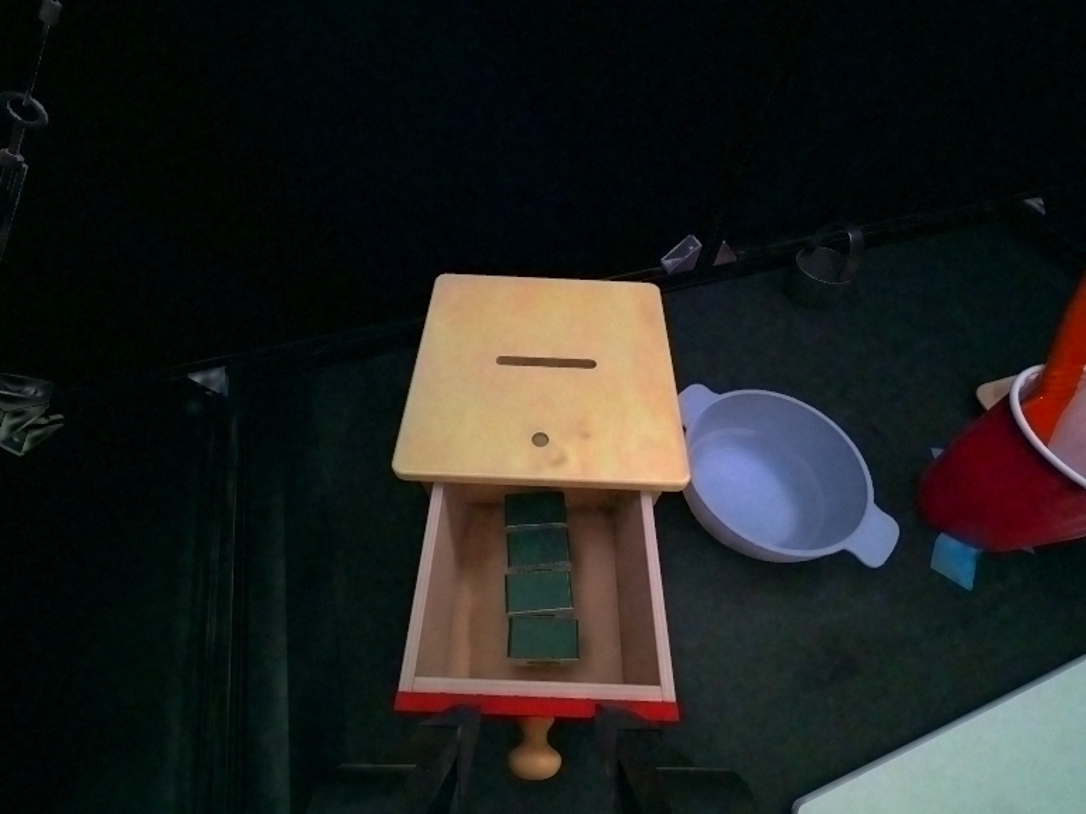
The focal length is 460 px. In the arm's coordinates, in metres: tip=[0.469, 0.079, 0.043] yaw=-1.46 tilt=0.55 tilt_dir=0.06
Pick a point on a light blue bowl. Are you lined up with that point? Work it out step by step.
Light blue bowl: at (775, 485)
Where the gripper would land: (536, 709)
Error right in the picture ≈ 0.182 m
Error up in the picture ≈ 0.143 m
Picture right, in the arm's axes = (cos(yaw), sin(yaw)) = (cos(-1.46), sin(-1.46)) = (0.111, -0.994)
Picture up, in the arm's axes = (-sin(yaw), cos(yaw)) = (0.994, 0.111)
Move = error right × picture right + error up × picture up = 0.182 × (0.111, -0.994) + 0.143 × (0.994, 0.111) = (0.162, -0.165) m
New position = tip + move = (0.469, 0.079) + (0.162, -0.165) = (0.631, -0.086) m
Length of the move = √(0.162² + (-0.165)²) = 0.231 m
Lined up (within 0.02 m)? 0.231 ≥ 0.02, so no
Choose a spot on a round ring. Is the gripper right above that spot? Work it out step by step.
Round ring: at (809, 290)
Where the gripper would land: (536, 709)
Error right in the picture ≈ 0.265 m
Error up in the picture ≈ 0.343 m
Picture right, in the arm's axes = (cos(yaw), sin(yaw)) = (cos(-1.46), sin(-1.46)) = (0.111, -0.994)
Picture up, in the arm's axes = (-sin(yaw), cos(yaw)) = (0.994, 0.111)
Move = error right × picture right + error up × picture up = 0.265 × (0.111, -0.994) + 0.343 × (0.994, 0.111) = (0.370, -0.225) m
New position = tip + move = (0.469, 0.079) + (0.370, -0.225) = (0.839, -0.146) m
Length of the move = √(0.370² + (-0.225)²) = 0.433 m
Lined up (within 0.02 m)? 0.433 ≥ 0.02, so no
